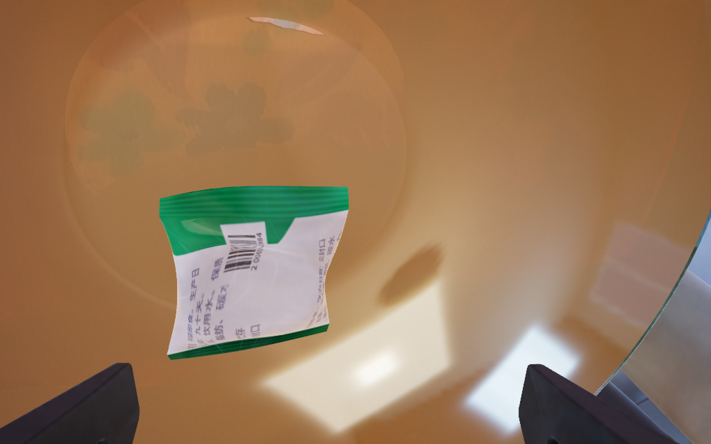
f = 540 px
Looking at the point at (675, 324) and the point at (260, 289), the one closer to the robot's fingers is the point at (260, 289).
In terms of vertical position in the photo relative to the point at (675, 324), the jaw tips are further down.
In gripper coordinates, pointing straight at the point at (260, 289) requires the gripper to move down.
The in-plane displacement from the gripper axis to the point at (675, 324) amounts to 18.0 centimetres right and 9.1 centimetres down.
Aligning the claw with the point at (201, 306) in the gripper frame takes 4.7 centimetres left and 2.8 centimetres down.
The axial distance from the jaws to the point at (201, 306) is 7.2 centimetres.
